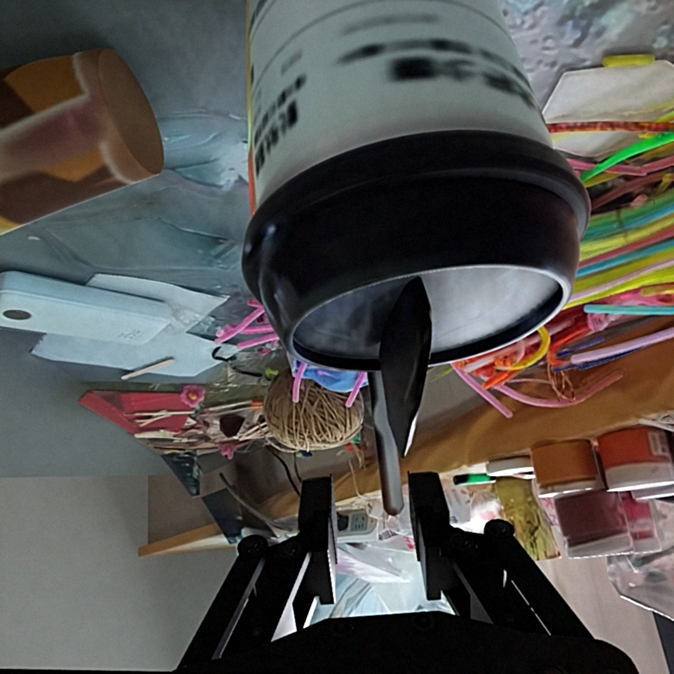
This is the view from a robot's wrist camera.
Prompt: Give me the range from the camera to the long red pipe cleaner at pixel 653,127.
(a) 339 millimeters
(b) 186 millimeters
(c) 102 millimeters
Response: (a) 339 millimeters

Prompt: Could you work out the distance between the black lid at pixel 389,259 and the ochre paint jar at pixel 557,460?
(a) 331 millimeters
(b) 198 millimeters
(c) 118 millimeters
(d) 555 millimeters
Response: (d) 555 millimeters

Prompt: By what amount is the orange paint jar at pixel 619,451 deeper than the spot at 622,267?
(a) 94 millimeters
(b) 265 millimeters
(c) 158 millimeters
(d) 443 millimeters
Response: (c) 158 millimeters

